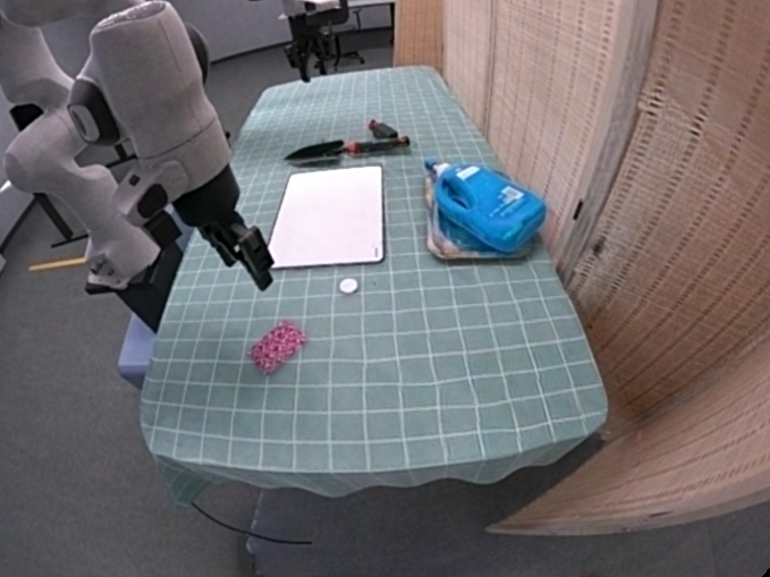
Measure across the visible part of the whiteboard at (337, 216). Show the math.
Actual size ≈ 22.8 cm
Edge pixels: (274, 221), (384, 214)
Size in the image = √((384 − 274)² + (221 − 214)²) = 110 px
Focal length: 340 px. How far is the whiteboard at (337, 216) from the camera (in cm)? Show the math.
Depth = focal length × actual size ÷ size in the image = 340 × 22.8 ÷ 110 = 70.5 cm
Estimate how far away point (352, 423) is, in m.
0.410
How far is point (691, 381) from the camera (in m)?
0.537
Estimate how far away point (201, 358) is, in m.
0.486
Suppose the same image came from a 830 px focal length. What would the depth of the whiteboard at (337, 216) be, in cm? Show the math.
Depth = focal length × actual size ÷ size in the image = 830 × 22.8 ÷ 110 = 172.0 cm
